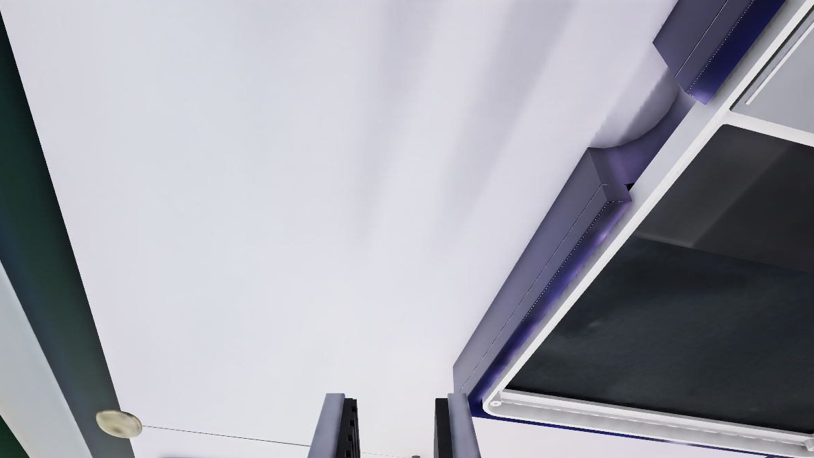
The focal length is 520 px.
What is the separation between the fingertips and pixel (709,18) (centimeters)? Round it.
Pixel (709,18) lies roughly 12 cm from the fingertips.
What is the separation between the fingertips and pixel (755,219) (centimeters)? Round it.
Pixel (755,219) lies roughly 11 cm from the fingertips.
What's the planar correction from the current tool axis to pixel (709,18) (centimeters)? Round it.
Go 6 cm to the right and 9 cm up.
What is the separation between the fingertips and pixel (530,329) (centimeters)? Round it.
Pixel (530,329) lies roughly 7 cm from the fingertips.
